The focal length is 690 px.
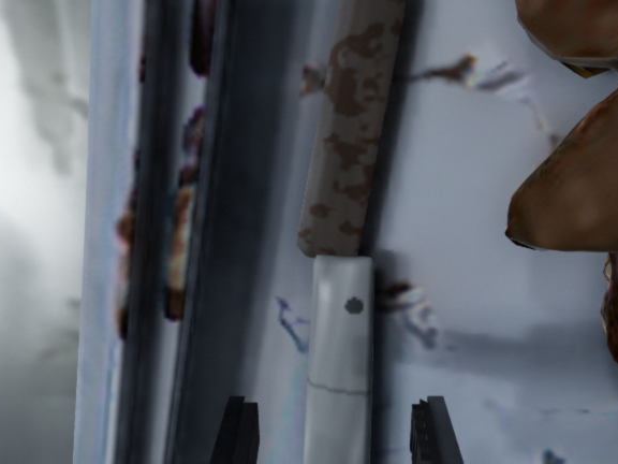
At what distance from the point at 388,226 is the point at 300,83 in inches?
1.77

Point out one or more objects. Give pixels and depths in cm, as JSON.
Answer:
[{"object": "knife", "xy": [347, 376], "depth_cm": 19.3}]

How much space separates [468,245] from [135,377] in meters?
0.095

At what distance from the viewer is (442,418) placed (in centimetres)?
14.8

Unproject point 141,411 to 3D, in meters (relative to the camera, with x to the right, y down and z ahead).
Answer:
(-0.044, 0.048, 0.184)

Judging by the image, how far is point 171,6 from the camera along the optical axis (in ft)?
0.474

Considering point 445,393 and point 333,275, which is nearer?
point 333,275

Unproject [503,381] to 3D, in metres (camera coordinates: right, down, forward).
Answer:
(0.058, 0.044, 0.202)

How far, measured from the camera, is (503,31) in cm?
16.6

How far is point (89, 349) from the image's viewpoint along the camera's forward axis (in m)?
0.166

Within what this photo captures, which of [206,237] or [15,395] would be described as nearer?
[206,237]

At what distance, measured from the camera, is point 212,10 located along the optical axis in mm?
145

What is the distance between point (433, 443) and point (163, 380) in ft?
0.244

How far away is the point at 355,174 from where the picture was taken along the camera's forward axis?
175mm

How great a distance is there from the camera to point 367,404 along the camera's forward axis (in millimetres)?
197

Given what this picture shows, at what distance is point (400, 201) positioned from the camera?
0.184 metres

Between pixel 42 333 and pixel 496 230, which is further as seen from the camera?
pixel 42 333

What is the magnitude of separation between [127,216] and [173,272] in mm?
21
